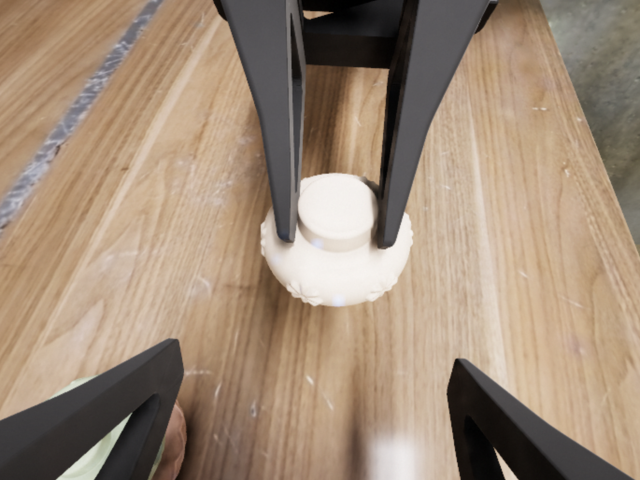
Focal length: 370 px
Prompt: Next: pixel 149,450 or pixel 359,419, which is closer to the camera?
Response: pixel 149,450

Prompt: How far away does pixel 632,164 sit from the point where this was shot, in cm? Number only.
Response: 104.4

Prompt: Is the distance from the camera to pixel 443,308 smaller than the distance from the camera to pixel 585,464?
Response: no

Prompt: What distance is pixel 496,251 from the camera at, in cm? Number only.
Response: 26.7

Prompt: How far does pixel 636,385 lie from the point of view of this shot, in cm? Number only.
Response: 21.4

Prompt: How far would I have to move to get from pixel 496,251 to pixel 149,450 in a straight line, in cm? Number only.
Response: 24.8

